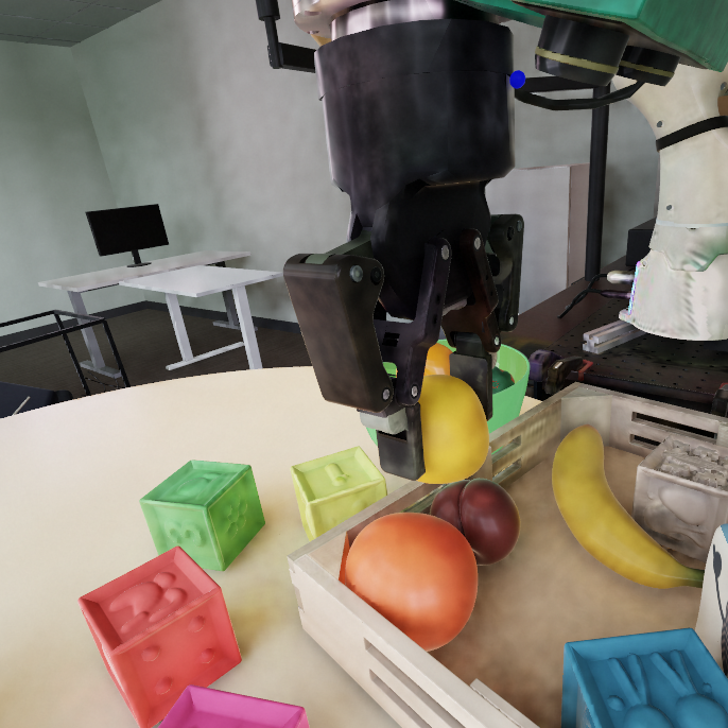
[INFO] camera-to-yellow banana near column 586, row 514 distance (m): 0.308
[INFO] depth reading for the spot at column 690, row 575 (m): 0.261
[INFO] depth reading for the red cube near column 156, row 624 (m): 0.250
[INFO] camera distance difference the spot at column 196, row 574 vs the spot at column 356, row 64 (m): 0.104
[INFO] range to the spot at column 490, row 683 (m): 0.242
